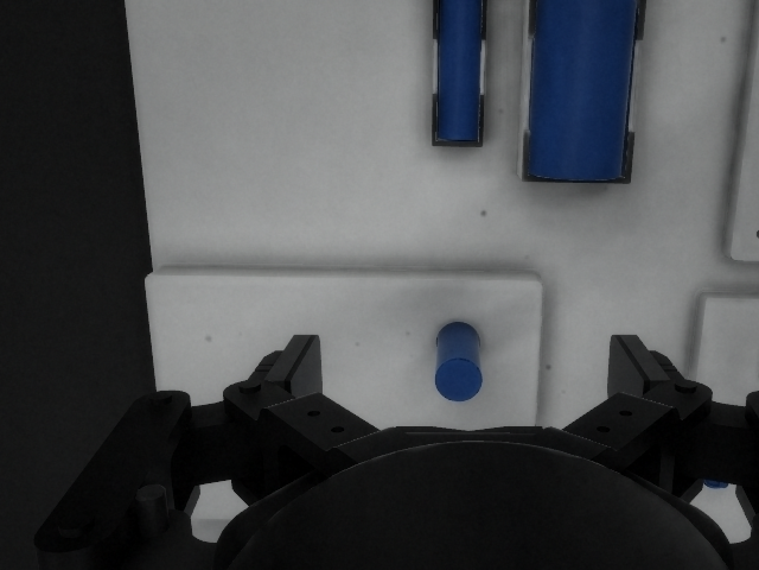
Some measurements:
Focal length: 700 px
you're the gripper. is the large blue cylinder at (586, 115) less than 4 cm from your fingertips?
No
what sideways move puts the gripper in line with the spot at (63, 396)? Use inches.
6.7 in left, more or less.
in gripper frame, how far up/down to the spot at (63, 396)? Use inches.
Go 1.8 in down.
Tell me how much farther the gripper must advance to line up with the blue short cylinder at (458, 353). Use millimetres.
24 mm from the fingertips.
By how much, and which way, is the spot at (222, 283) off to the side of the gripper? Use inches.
That's 3.6 in left.
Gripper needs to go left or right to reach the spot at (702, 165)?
Easy: right.
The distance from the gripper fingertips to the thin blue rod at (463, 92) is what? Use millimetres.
My estimate: 95 mm.
